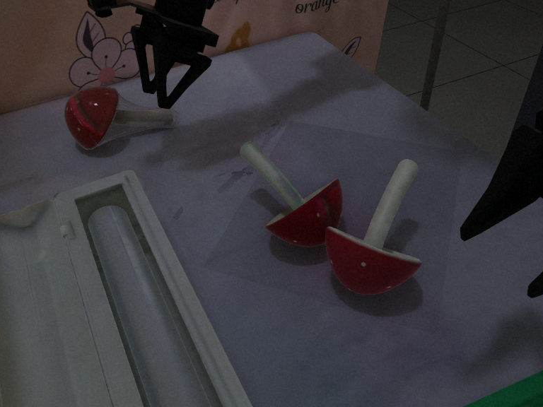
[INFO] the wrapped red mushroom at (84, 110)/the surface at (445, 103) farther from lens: the surface at (445, 103)
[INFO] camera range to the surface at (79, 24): 0.760 metres
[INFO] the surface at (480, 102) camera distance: 2.108 metres
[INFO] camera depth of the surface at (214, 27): 0.870 metres
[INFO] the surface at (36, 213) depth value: 0.508 metres
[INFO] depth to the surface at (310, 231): 0.498 metres
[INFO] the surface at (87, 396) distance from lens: 0.365 metres
